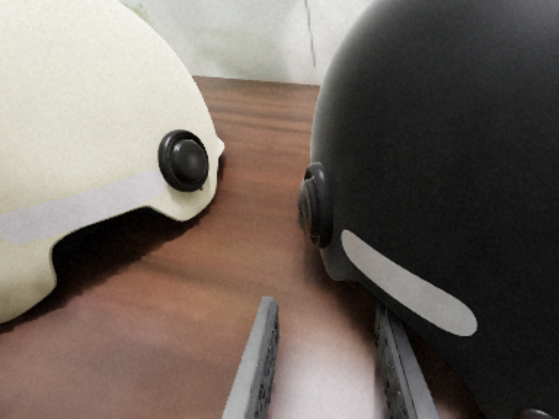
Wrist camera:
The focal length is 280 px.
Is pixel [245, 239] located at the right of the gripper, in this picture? No.
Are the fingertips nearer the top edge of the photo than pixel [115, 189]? No.
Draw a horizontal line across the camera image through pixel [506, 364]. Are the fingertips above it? Yes.
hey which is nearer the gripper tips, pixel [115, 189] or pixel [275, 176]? pixel [115, 189]
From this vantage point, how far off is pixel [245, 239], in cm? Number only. 18.5
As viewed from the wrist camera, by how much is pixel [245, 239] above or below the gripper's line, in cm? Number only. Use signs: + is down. -0.4
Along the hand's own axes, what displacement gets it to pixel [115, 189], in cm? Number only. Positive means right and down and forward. [-10.8, -4.6, 4.1]
